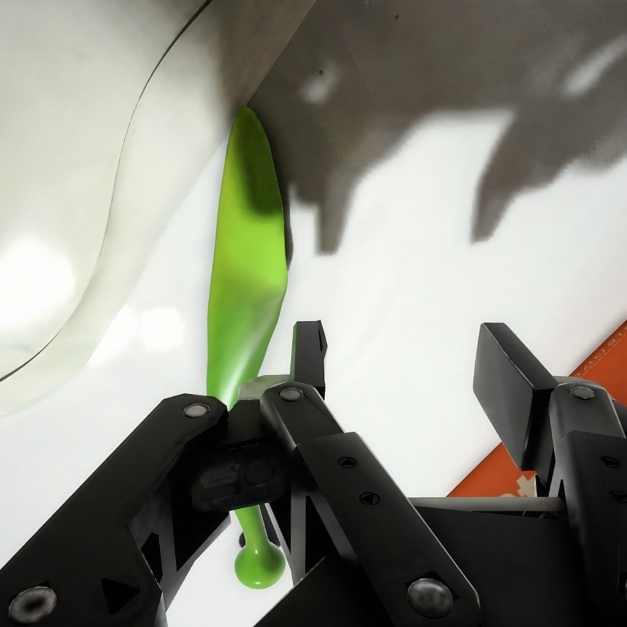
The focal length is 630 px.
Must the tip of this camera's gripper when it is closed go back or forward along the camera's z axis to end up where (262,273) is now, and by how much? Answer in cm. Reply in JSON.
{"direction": "forward", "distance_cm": 2.1}

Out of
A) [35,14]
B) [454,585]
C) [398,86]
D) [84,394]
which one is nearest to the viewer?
[454,585]

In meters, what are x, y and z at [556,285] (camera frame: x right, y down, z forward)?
(0.087, -0.010, 0.224)

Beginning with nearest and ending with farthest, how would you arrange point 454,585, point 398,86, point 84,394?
point 454,585 < point 398,86 < point 84,394

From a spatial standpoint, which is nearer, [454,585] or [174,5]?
[454,585]

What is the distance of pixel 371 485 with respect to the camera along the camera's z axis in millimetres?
91

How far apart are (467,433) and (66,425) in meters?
0.150

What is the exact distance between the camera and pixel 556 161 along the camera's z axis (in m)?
0.205

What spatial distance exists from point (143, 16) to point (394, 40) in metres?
0.070

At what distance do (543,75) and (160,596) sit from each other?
0.596ft

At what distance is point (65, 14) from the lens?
16.0 centimetres

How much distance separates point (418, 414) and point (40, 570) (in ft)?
0.576

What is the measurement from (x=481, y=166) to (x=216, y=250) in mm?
89

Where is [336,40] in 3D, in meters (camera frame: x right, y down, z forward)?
(0.007, -0.079, 0.181)

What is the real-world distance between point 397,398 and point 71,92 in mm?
148

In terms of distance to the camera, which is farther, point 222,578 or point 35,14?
point 222,578

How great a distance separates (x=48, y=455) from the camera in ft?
0.734

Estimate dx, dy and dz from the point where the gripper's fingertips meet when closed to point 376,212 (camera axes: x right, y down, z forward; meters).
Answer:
(-0.003, -0.043, 0.031)

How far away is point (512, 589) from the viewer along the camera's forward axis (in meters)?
0.083

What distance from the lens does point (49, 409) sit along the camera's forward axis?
0.216 metres

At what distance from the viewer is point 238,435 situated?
0.119 meters

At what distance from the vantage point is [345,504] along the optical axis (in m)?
0.087

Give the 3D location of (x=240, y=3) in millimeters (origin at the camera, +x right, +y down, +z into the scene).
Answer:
(-20, -83, 168)

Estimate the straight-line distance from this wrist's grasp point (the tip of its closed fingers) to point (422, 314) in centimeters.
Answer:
5.2

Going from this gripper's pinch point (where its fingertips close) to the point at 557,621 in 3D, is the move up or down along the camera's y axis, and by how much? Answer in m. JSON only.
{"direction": "down", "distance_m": 0.028}

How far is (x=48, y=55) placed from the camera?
164mm

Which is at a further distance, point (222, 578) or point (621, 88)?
point (222, 578)
